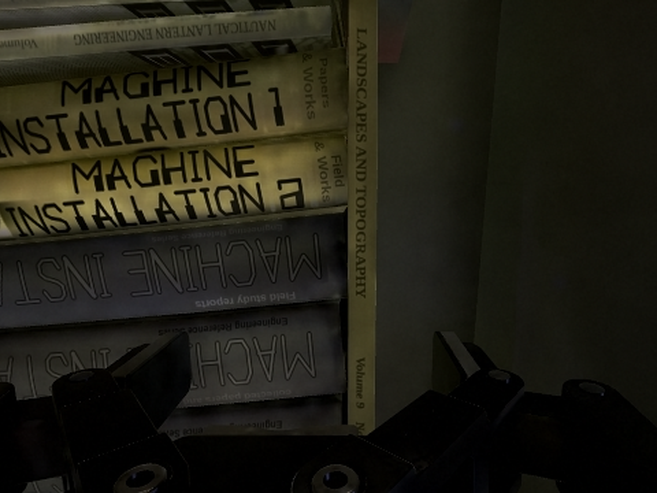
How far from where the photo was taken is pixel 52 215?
0.549 feet

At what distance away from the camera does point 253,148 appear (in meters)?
0.156

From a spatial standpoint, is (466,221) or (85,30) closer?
(85,30)

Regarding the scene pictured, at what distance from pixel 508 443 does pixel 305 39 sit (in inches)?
5.39

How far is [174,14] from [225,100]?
0.035 metres

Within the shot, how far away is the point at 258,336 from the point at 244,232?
43 mm

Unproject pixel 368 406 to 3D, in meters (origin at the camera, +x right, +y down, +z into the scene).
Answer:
(0.013, 0.051, 0.129)

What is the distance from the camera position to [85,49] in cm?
14.6

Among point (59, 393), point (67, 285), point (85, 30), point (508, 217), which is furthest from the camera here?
point (508, 217)

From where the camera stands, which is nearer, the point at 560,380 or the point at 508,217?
the point at 560,380

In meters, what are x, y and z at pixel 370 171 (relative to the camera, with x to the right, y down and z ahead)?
(0.013, -0.022, 0.121)

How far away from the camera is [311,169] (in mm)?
155

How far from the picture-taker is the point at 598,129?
0.160 meters

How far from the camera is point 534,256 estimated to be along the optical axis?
0.217m

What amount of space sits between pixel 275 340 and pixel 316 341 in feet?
0.055

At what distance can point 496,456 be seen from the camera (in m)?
0.092

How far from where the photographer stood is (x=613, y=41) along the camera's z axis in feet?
0.497
